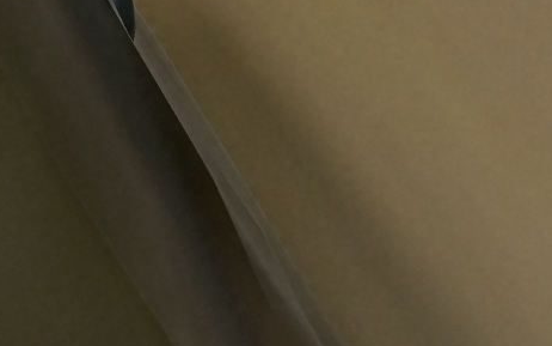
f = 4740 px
The front-to-back separation from pixel x=170, y=309 back to pixel x=385, y=26 is 0.2 m.
As the crow flies, pixel x=56, y=301 to pixel x=385, y=26 is 0.3 m.
In the real scene, pixel x=34, y=109 and pixel x=339, y=314 are separated by 0.3 m, point to point.
Comparing pixel x=143, y=314 and pixel x=425, y=279, the more distant object is pixel x=425, y=279.
As the crow flies, pixel x=425, y=279 to pixel x=143, y=314 is 0.3 m.
For pixel x=339, y=314 versus pixel x=34, y=109, the deeper object is pixel x=339, y=314.
From the viewpoint of this photo, pixel x=56, y=301 is 1.2 m away.
